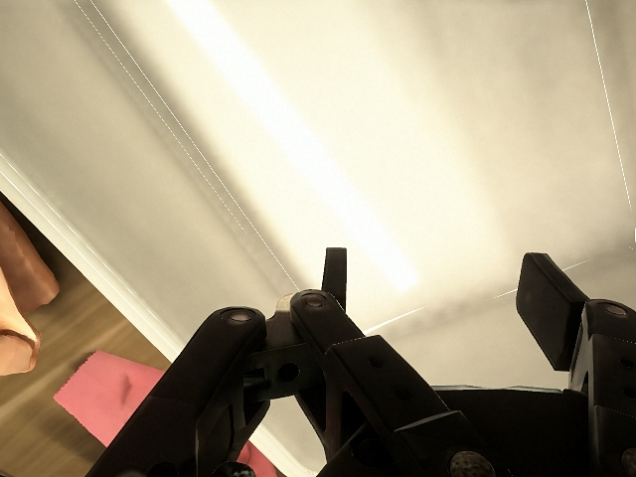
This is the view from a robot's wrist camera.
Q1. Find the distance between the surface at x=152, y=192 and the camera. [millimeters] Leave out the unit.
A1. 248

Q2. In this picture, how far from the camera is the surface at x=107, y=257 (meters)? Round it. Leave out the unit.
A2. 0.21

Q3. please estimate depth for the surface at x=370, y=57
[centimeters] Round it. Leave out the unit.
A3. 25

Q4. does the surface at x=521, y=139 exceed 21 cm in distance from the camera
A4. Yes

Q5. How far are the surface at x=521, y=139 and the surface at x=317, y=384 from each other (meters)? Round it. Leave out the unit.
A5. 0.20

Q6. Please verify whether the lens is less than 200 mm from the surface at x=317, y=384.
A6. Yes

